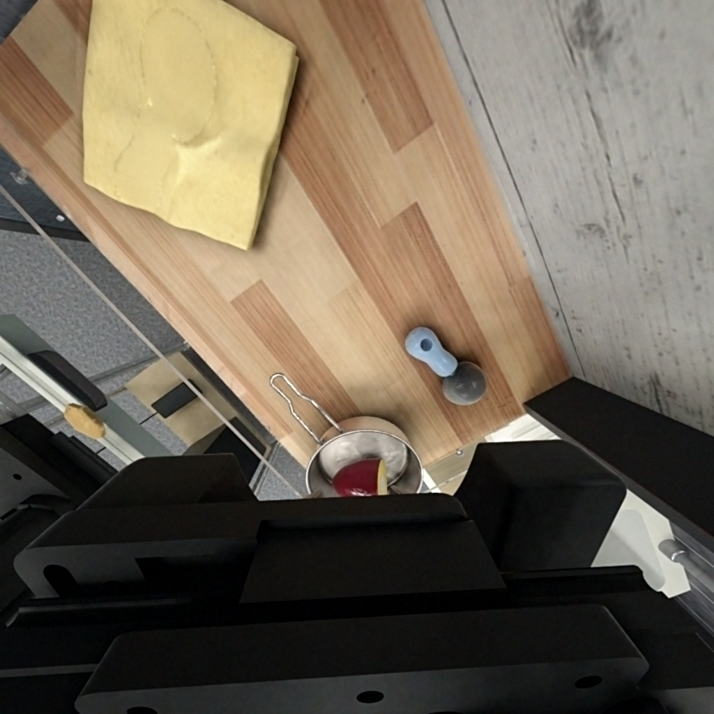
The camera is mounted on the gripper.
### Please determine how far apart the surface at (x=478, y=243) and the yellow cloth seen at (x=154, y=86) are. Use millimetres. Format: JSON
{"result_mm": 217}

### distance from camera to the yellow cloth seen at (x=154, y=86)? Use millimetres. Format: JSON
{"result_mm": 133}

### Measure how far the surface at (x=424, y=174) and the scoop seen at (x=422, y=342) are from each other. Use millimetres. Format: JSON
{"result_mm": 114}

### Estimate the distance that separates the surface at (x=102, y=204) and the surface at (x=374, y=114). Use millimetres. Format: JSON
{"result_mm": 188}

### How far is the scoop seen at (x=422, y=342) from where the picture was taken? Use millimetres. Format: JSON
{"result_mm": 189}

